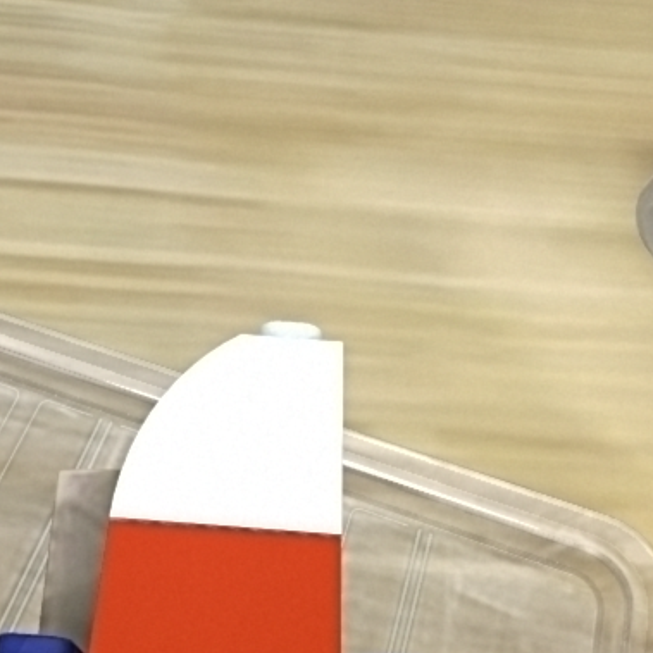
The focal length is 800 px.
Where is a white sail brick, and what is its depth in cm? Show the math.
Location: (245, 441)
Endpoints: (146, 417), (342, 431)
Size in the image = sqrt((342 - 146)^2 + (431 - 417)^2) = 196 px
Actual size: about 2.9 cm
Depth = focal length * actual size / size in the image = 800 * 2.9 / 196 = 11.8 cm
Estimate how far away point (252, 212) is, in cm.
31.0
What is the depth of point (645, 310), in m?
0.295
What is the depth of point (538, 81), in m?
0.353
